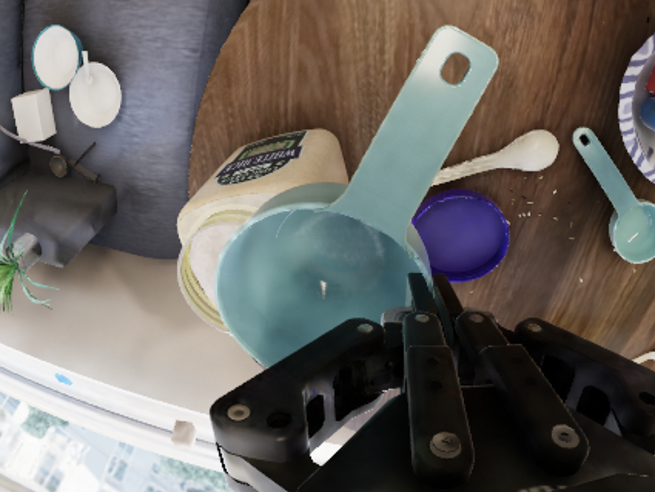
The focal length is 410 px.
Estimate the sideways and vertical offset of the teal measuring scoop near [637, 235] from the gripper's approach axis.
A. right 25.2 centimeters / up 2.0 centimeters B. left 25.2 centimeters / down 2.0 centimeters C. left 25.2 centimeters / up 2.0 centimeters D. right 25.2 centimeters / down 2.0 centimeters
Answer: D. right 25.2 centimeters / down 2.0 centimeters
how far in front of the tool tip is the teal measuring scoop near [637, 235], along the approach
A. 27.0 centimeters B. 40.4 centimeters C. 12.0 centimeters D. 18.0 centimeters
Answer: D. 18.0 centimeters
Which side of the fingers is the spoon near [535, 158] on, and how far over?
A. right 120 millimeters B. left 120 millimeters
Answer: A. right 120 millimeters
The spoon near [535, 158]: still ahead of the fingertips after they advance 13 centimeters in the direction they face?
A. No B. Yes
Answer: B. Yes
